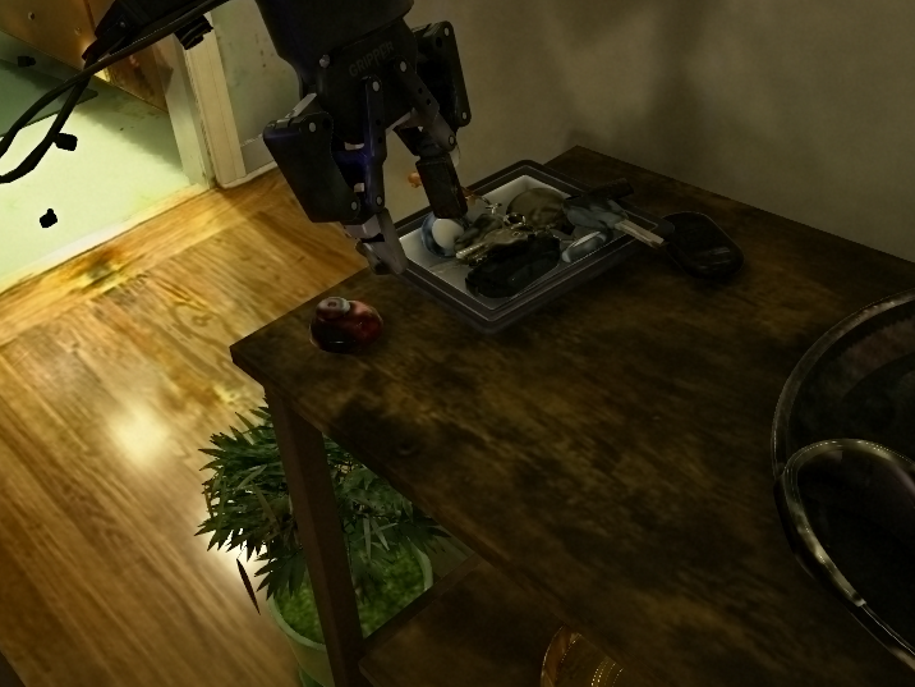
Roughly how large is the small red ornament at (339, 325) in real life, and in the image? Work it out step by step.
True size: about 4.5 cm
Edges: (311, 320), (380, 334)
Size in the image = sqrt((380 - 311)^2 + (334 - 320)^2) = 70 px
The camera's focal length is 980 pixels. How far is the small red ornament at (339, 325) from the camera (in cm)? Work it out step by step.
Distance = focal length * true size / size in the image = 980 * 4.5 / 70 = 63.0 cm
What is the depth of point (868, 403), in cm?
49.8
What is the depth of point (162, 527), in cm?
155.5
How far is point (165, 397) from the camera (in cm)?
181.5
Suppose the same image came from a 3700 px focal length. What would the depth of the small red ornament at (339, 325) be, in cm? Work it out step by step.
Distance = focal length * true size / size in the image = 3700 * 4.5 / 70 = 237.9 cm
